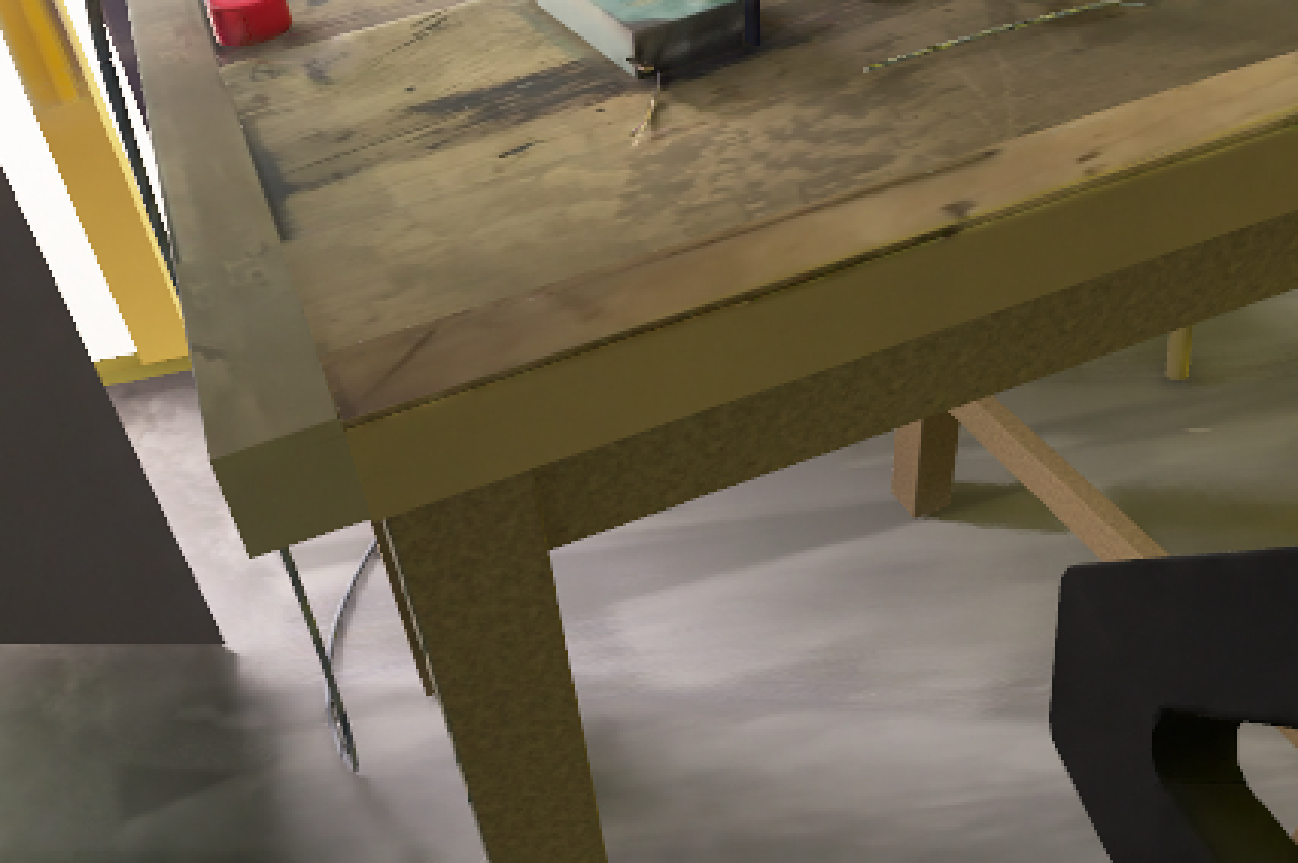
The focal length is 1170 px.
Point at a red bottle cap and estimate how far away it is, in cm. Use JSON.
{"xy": [247, 1], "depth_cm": 45.1}
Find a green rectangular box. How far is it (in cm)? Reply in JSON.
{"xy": [664, 13], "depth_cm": 37.5}
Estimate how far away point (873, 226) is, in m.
0.29
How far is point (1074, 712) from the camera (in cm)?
8.9
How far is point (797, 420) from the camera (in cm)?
37.5
